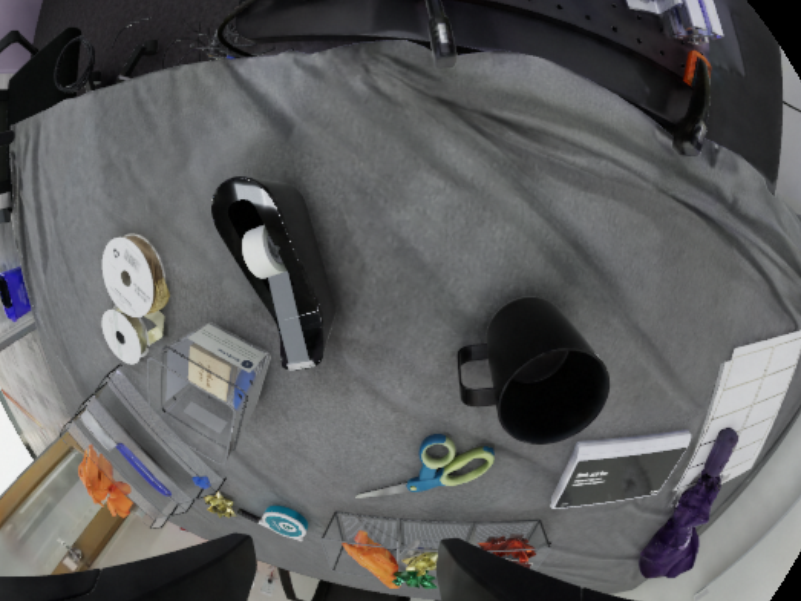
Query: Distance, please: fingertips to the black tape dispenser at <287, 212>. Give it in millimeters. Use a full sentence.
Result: The distance separating the black tape dispenser at <287, 212> from the fingertips is 227mm.
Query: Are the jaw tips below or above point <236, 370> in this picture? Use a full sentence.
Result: In the picture, the jaw tips are below point <236, 370>.
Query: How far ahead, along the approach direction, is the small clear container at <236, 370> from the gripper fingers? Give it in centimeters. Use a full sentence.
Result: In the pointing direction, the distance still to close between the jaws and the small clear container at <236, 370> is 24.0cm.
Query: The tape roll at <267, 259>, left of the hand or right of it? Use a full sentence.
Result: Horizontally, the tape roll at <267, 259> is offset from the gripper to the left.
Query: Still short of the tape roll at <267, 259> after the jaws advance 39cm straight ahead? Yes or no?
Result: No
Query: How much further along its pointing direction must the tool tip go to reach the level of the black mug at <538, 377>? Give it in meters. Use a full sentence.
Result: Along the gripper's pointing direction, the black mug at <538, 377> lies ahead of the fingertips by 0.212m.
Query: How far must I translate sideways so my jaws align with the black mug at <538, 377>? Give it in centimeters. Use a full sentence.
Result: With respect to the gripper tips, the lateral displacement of the black mug at <538, 377> is 15.8cm right.
